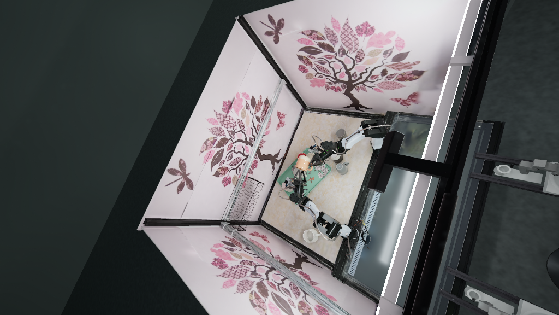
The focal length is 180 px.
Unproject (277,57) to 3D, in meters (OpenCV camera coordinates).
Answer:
(-0.013, -0.699, 1.278)

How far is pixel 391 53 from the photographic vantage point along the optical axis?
0.897m

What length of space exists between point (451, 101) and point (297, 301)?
923 millimetres

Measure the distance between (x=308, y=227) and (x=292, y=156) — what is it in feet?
2.051

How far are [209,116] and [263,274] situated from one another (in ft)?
2.964

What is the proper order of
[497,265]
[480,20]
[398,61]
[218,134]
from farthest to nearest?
[497,265]
[218,134]
[398,61]
[480,20]

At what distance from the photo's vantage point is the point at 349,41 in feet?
3.025

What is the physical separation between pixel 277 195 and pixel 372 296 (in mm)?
946

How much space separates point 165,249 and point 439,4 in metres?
1.431

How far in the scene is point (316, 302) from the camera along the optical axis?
86.5 cm

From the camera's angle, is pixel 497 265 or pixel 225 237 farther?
pixel 497 265

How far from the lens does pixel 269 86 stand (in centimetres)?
140.9

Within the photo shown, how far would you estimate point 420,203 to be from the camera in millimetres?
416

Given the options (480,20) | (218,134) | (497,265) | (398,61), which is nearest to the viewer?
(480,20)

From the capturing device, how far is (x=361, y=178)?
133.7cm

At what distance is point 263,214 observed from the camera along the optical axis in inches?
65.57

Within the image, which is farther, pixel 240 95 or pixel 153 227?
pixel 240 95

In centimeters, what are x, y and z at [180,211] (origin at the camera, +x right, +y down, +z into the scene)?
(-57.8, 31.9, 107.0)

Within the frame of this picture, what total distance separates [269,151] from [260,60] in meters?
0.717

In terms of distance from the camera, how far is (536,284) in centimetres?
127.2

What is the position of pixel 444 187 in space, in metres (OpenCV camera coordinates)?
(0.343, 0.063, 0.379)

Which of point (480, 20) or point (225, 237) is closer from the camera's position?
point (480, 20)

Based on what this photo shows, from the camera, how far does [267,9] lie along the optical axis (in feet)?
3.055
